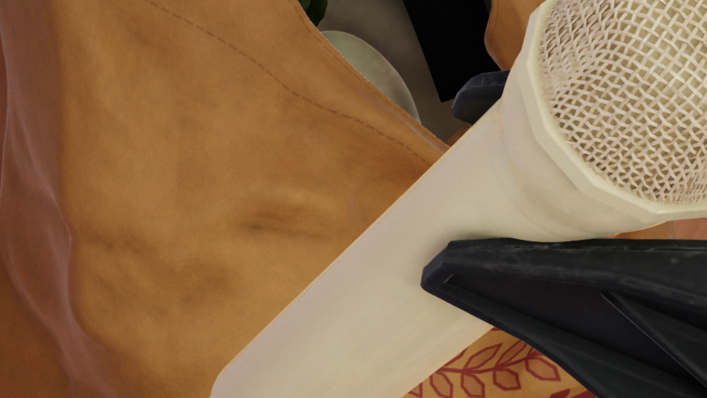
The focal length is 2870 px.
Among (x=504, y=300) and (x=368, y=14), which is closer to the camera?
(x=504, y=300)

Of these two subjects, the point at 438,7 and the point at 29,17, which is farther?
the point at 438,7

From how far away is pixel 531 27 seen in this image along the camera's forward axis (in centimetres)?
52.9

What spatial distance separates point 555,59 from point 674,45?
0.027 meters

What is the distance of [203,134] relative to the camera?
0.980 metres

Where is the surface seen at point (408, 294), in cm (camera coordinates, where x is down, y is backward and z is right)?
(2.0, -59.0, 1.1)

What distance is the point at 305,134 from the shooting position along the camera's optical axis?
997 millimetres

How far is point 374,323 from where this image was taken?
0.604 m

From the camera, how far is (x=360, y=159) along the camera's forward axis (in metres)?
1.006

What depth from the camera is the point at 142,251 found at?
0.978 meters

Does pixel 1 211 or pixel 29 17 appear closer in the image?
pixel 29 17

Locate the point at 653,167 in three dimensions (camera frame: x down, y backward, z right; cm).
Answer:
(-0.6, -51.3, 5.4)

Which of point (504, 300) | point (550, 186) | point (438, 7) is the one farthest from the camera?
point (438, 7)

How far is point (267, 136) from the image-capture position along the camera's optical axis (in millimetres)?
988

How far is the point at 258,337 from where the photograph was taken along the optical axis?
659 mm

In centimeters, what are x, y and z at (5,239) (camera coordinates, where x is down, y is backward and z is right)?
(1.6, -110.9, -13.5)

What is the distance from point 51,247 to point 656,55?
1.868 ft

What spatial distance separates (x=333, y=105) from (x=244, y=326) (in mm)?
83

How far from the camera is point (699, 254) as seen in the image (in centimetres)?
54.0

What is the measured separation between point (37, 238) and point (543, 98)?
1.863ft

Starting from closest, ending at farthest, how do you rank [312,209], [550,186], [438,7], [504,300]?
[550,186]
[504,300]
[312,209]
[438,7]

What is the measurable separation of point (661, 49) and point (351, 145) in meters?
0.502

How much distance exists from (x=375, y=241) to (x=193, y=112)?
0.389 metres
